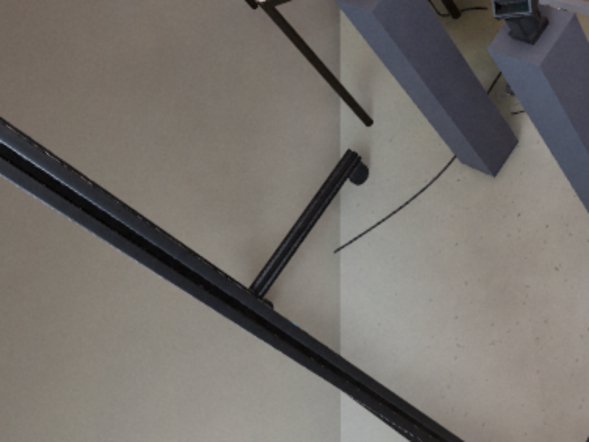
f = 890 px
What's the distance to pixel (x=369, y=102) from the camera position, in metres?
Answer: 3.13 m
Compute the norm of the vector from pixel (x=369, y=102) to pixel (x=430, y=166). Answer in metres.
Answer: 0.41 m
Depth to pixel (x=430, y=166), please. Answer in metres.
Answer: 2.85 m
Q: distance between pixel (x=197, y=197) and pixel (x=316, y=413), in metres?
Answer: 1.05 m
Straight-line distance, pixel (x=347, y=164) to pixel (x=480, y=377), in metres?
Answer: 0.82 m
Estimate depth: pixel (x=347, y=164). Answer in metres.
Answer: 2.87 m
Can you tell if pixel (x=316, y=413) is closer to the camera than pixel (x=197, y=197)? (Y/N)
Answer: Y
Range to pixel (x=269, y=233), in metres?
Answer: 3.09 m
